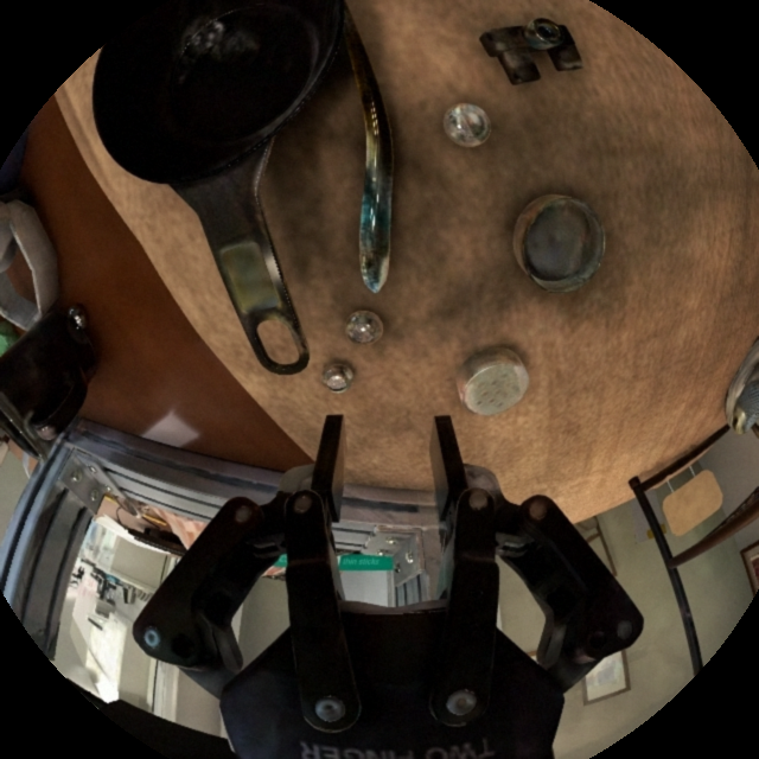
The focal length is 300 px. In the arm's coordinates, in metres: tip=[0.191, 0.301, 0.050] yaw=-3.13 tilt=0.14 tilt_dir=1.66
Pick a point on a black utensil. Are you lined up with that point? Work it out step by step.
Black utensil: pixel (231, 90)
Spot straight below the gripper: (385, 362)
Offset right in the picture ≈ -0.058 m
Offset up in the picture ≈ 0.139 m
Picture right, in the arm's axes = (cos(yaw), sin(yaw)) = (cos(-3.13), sin(-3.13)) = (-1.000, -0.012)
Picture up, in the arm's axes = (-sin(yaw), cos(yaw)) = (0.012, -1.000)
Move = offset right · picture right + offset up · picture up = -0.058 · (-1.000, -0.012) + 0.139 · (0.012, -1.000) = (0.060, -0.138) m
Target = tip + move = (0.191, 0.301) + (0.060, -0.138) = (0.251, 0.163) m
Length of the move = √(0.060² + (-0.138)²) = 0.150 m
Lined up (within 0.02 m)? 0.150 ≥ 0.02, so no
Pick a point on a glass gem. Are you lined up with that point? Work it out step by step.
Glass gem: pixel (339, 375)
Spot straight below the gripper: (385, 362)
Offset right in the picture ≈ -0.024 m
Offset up in the picture ≈ -0.002 m
Picture right, in the arm's axes = (cos(yaw), sin(yaw)) = (cos(-3.13), sin(-3.13)) = (-1.000, -0.012)
Picture up, in the arm's axes = (-sin(yaw), cos(yaw)) = (0.012, -1.000)
Move = offset right · picture right + offset up · picture up = -0.024 · (-1.000, -0.012) + (-0.002) · (0.012, -1.000) = (0.024, 0.002) m
Target = tip + move = (0.191, 0.301) + (0.024, 0.002) = (0.215, 0.303) m
Length of the move = √(0.024² + 0.002²) = 0.024 m
Lined up (within 0.02 m)? 0.024 ≥ 0.02, so no
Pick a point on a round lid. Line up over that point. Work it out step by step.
Round lid: pixel (563, 266)
Spot straight below the gripper: (385, 362)
Offset right in the picture ≈ 0.085 m
Offset up in the picture ≈ 0.063 m
Picture right, in the arm's axes = (cos(yaw), sin(yaw)) = (cos(-3.13), sin(-3.13)) = (-1.000, -0.012)
Picture up, in the arm's axes = (-sin(yaw), cos(yaw)) = (0.012, -1.000)
Move = offset right · picture right + offset up · picture up = 0.085 · (-1.000, -0.012) + 0.063 · (0.012, -1.000) = (-0.084, -0.064) m
Target = tip + move = (0.191, 0.301) + (-0.084, -0.064) = (0.107, 0.237) m
Length of the move = √((-0.084)² + (-0.064)²) = 0.106 m
Lined up before moving (within 0.02 m)? 0.106 ≥ 0.02, so no
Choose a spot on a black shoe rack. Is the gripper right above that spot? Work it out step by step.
Black shoe rack: pixel (636, 484)
Spot straight below the gripper: (385, 362)
Offset right in the picture ≈ 0.348 m
Offset up in the picture ≈ -0.197 m
Picture right, in the arm's axes = (cos(yaw), sin(yaw)) = (cos(-3.13), sin(-3.13)) = (-1.000, -0.012)
Picture up, in the arm's axes = (-sin(yaw), cos(yaw)) = (0.012, -1.000)
Move = offset right · picture right + offset up · picture up = 0.348 · (-1.000, -0.012) + (-0.197) · (0.012, -1.000) = (-0.350, 0.193) m
Target = tip + move = (0.191, 0.301) + (-0.350, 0.193) = (-0.159, 0.494) m
Length of the move = √((-0.350)² + 0.193²) = 0.400 m
Lined up (within 0.02 m)? 0.400 ≥ 0.02, so no
